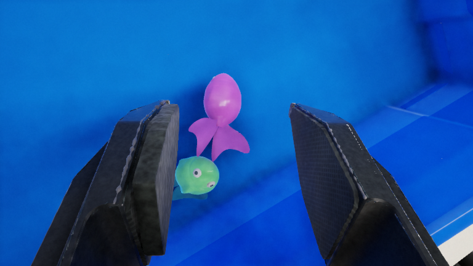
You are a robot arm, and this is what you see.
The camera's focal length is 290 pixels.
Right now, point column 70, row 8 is 9 centimetres from the gripper tips.
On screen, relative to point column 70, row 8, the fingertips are lower.
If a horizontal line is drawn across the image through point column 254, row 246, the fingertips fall above it.
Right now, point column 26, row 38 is 10 centimetres from the gripper tips.
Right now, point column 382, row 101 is 11 centimetres from the gripper tips.
